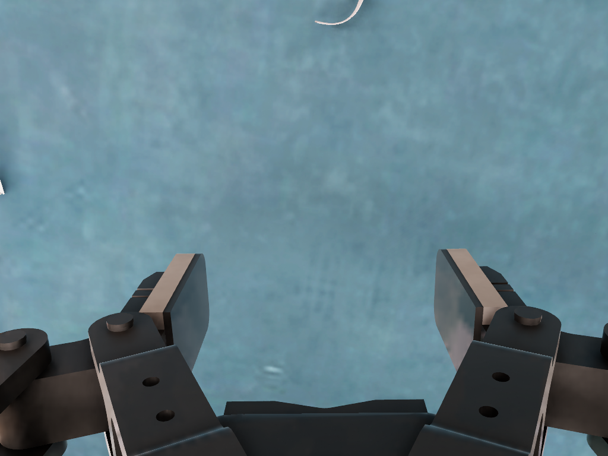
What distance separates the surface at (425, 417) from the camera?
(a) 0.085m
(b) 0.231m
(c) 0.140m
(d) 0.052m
(a)
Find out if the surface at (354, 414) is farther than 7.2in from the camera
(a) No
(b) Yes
(a)
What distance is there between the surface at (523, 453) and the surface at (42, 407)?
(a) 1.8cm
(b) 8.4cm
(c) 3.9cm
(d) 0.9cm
(b)
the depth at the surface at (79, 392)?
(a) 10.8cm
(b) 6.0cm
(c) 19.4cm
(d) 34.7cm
(a)
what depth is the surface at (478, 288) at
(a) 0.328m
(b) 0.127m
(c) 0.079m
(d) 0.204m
(b)
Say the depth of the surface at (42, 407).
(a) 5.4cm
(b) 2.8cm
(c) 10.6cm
(c)
